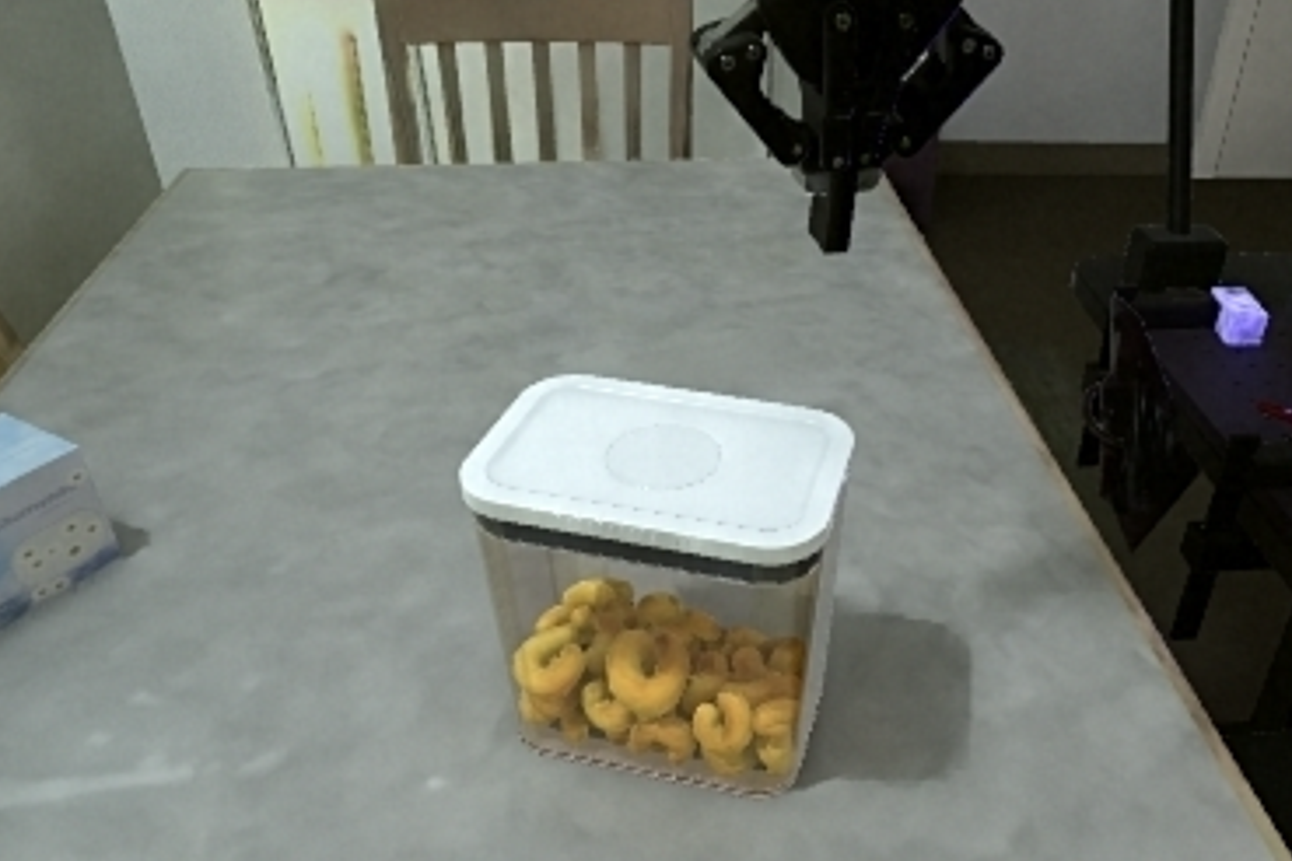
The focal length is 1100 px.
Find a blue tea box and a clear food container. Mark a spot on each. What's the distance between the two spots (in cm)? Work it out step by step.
Blue tea box: at (12, 484), depth ≈ 58.1 cm
Clear food container: at (660, 663), depth ≈ 48.4 cm
Difference across the image ≈ 36.4 cm
Depth difference = 58.1 − 48.4 = 9.7 cm
Distance = √(difference across the image² + depth difference²) = √(36.4² + 9.7²) = 37.7 cm
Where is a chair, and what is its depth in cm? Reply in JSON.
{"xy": [607, 5], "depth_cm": 148.4}
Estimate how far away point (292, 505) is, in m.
0.700
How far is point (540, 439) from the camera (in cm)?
49.0
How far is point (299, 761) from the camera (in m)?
0.535
